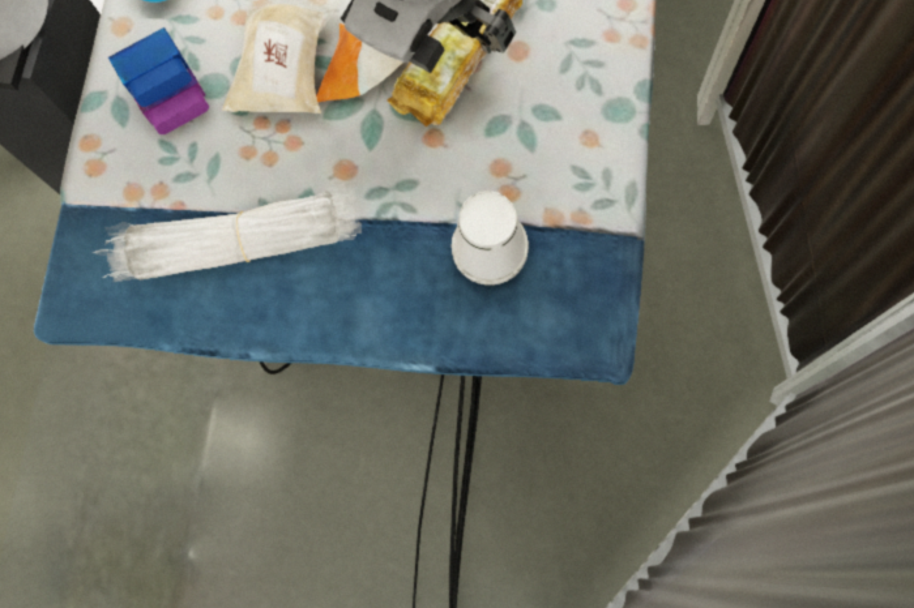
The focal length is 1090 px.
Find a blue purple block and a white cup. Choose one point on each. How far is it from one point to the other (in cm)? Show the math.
Blue purple block: pixel (165, 99), depth ≈ 111.3 cm
White cup: pixel (482, 248), depth ≈ 99.7 cm
Gap across the image ≈ 35.8 cm
Depth gap = 111.3 - 99.7 = 11.6 cm
Distance = sqrt(gap across the image^2 + depth gap^2) = sqrt(35.8^2 + 11.6^2) = 37.6 cm
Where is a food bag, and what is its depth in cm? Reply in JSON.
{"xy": [282, 34], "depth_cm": 111.7}
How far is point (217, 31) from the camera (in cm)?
117.4
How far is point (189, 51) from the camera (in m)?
1.166
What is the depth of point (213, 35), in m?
1.173
